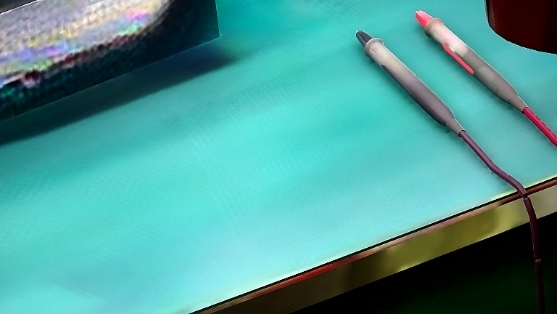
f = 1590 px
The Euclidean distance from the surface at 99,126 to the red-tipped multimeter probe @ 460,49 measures 0.235 metres.
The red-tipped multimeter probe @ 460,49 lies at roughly 1.020 metres from the camera.
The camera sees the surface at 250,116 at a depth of 1.000 metres.
